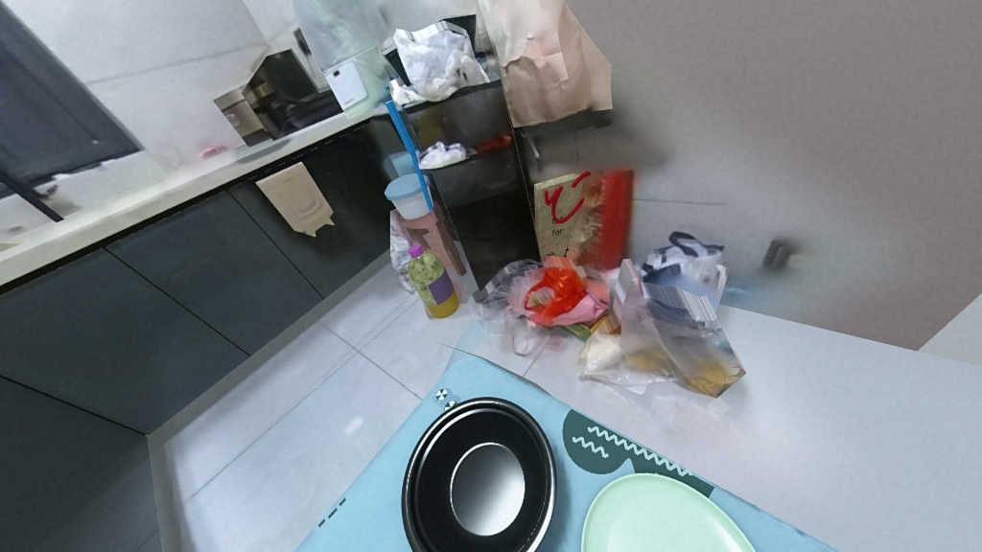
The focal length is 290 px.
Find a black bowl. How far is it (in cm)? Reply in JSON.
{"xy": [489, 460], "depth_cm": 34.3}
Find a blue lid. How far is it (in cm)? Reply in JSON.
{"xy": [411, 189], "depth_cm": 110.5}
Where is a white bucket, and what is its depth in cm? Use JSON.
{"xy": [407, 211], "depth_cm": 116.3}
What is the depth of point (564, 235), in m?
1.10
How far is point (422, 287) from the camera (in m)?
1.11
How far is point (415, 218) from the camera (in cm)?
118.7
